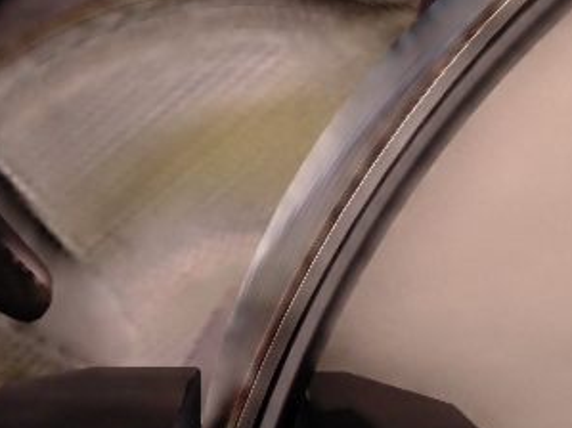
Report the depth value at the surface at (440, 333). Report lengths in cm. Roughly is fine. Number only. -> 10
Say which is nearer to the lens: the surface at (393, 100) or the surface at (176, 65). -> surface at (393, 100)
Depth reading at the surface at (463, 423) (cm)? Roughly is fine. Number only. -> 8
depth from camera for the surface at (209, 427)
Report lengths in cm. Roughly is fine. Number only. -> 9
If I'm looking through this camera, how far away is the surface at (551, 155) (cm)? Roughly is fine. Number only. -> 10
Please tell me the depth of the surface at (198, 81) as seen from the camera. Report lengths in cm. Roughly is fine. Number only. -> 15
